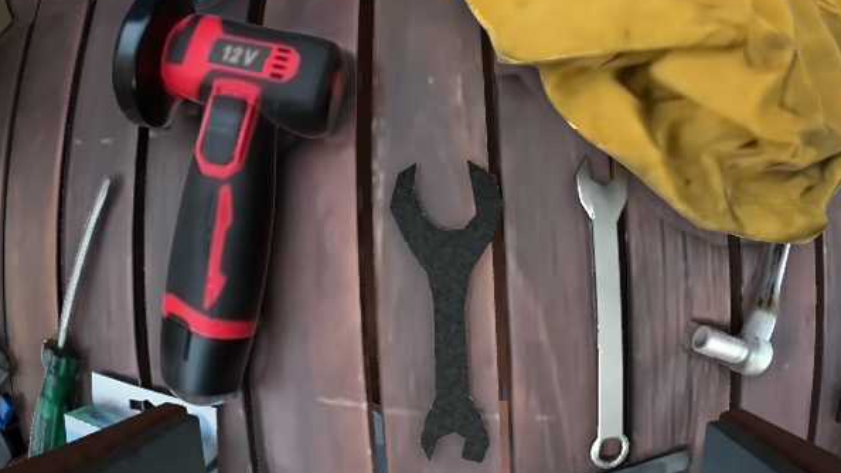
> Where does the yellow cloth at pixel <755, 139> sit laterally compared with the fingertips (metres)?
right 0.144
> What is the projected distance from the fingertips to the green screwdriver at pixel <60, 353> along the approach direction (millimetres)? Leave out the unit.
152
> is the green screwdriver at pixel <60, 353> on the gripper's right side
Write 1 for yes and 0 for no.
0
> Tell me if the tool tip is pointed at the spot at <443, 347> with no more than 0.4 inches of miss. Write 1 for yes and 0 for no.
0
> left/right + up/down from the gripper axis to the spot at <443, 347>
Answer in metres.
left 0.011, then down 0.019
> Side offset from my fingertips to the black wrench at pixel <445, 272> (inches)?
left 0.4
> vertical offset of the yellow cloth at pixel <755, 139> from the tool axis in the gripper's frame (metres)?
up 0.085
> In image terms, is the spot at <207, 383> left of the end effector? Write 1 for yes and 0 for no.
1
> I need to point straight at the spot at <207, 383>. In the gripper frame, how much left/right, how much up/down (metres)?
left 0.126, then down 0.035
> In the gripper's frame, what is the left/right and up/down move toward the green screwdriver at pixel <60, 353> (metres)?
left 0.253, then down 0.041
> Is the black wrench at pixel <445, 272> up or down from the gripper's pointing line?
up
